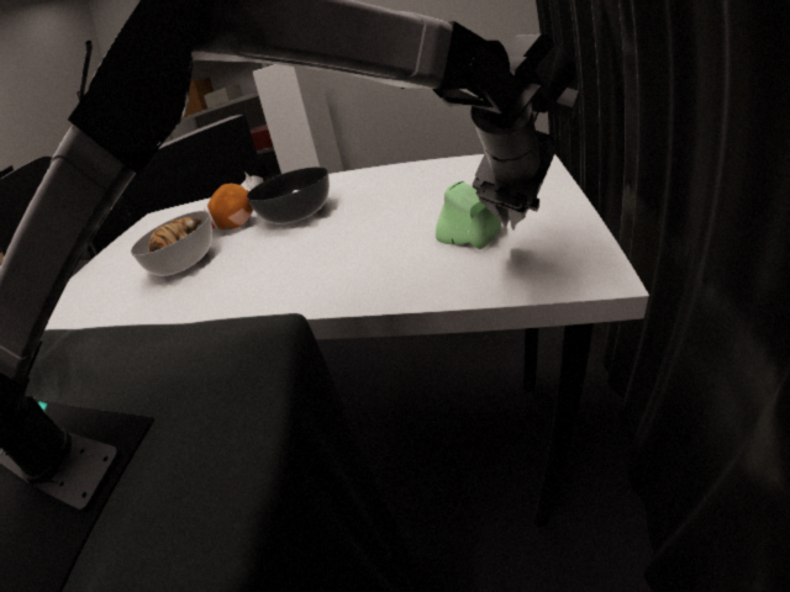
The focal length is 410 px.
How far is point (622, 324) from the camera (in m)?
1.035
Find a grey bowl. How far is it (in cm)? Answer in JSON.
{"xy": [179, 249], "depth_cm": 64.0}
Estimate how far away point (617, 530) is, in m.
0.799
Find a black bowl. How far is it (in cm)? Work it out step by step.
Pixel: (270, 193)
Edge pixels: (253, 209), (329, 184)
Span in the image = √((329 − 253)² + (209 − 184)²) = 80 px
Actual span ≈ 15.3 cm
Depth = focal length × actual span / span in the image = 410 × 15.3 / 80 = 78.4 cm
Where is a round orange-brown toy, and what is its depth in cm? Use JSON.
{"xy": [225, 207], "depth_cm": 76.5}
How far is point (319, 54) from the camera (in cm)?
23.9
